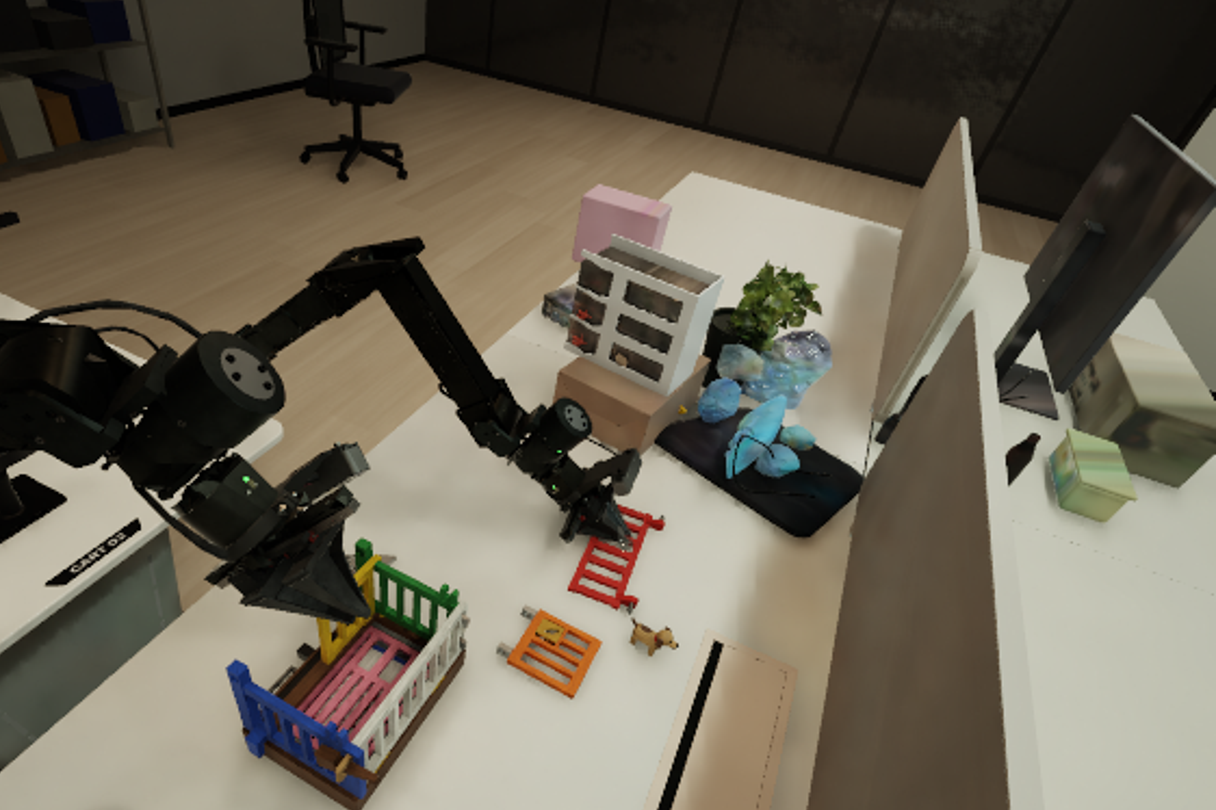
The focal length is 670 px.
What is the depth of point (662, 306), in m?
1.005
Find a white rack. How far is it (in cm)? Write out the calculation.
Pixel: (627, 315)
Edges: (577, 291), (704, 339)
Size in the image = sqrt((704 - 577)**2 + (339 - 291)**2) = 136 px
Actual size ~ 21.8 cm
Distance from the camera = focal length * actual size / size in the image = 670 * 21.8 / 136 = 107.4 cm
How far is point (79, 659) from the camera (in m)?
1.039
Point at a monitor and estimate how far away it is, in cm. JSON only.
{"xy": [1134, 180], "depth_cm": 119.4}
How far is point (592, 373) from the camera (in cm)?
110.2
